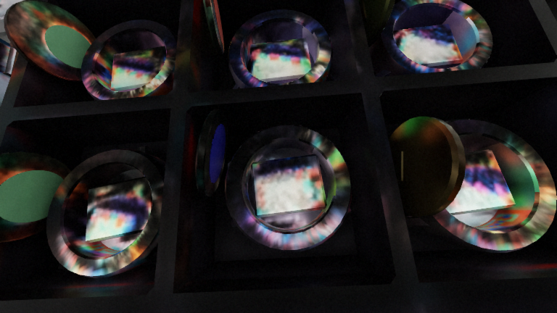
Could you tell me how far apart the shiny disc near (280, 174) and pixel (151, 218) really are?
51 mm

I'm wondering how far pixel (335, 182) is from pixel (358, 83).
36 mm

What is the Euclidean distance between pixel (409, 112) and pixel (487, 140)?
29 mm

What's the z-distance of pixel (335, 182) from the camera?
72 mm

